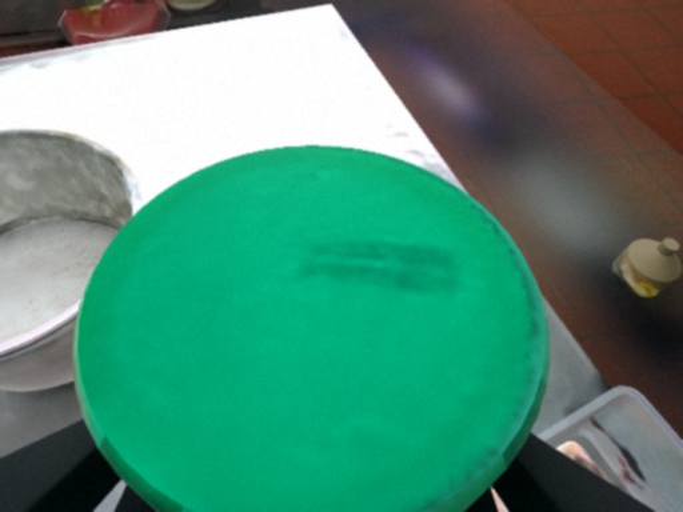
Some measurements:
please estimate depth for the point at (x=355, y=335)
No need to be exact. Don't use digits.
two inches
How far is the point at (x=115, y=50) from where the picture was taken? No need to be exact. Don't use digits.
twenty-two inches
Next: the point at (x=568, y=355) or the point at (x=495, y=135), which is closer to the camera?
the point at (x=568, y=355)
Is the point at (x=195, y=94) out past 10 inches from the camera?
yes
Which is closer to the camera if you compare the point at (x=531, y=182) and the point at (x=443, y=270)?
the point at (x=443, y=270)
